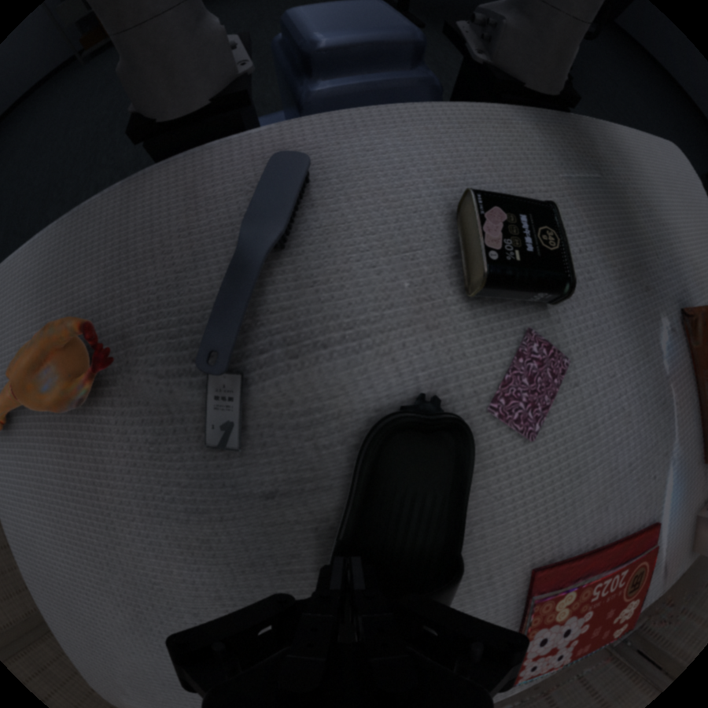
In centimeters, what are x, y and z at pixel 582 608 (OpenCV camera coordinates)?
(25.6, 28.2, 20.9)

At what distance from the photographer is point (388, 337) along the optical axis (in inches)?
10.29

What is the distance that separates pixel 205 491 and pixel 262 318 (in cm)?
15.9

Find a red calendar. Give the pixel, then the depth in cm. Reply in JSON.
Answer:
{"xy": [563, 632], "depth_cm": 20.5}

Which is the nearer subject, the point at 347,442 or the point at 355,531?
the point at 355,531

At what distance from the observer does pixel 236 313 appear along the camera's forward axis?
0.723 feet

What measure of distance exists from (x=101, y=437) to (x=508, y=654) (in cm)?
35.1

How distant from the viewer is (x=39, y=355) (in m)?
0.18

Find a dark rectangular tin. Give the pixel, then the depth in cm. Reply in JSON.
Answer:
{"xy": [514, 267], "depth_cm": 22.3}

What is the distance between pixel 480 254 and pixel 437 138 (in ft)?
0.57

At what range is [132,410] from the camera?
0.808ft

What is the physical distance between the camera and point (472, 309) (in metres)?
0.27

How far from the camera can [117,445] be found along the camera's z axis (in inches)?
9.49

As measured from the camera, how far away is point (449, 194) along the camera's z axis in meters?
0.28

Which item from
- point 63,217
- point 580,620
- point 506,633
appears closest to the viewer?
point 506,633

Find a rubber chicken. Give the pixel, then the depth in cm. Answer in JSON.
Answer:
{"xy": [46, 381], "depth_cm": 18.7}

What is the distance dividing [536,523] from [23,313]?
643 millimetres

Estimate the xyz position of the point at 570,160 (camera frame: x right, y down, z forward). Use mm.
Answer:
(289, -255, 301)

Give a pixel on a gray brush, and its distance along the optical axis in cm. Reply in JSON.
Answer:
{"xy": [248, 260], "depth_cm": 23.0}

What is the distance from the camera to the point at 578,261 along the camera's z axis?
27.9 centimetres

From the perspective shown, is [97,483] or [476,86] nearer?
[97,483]
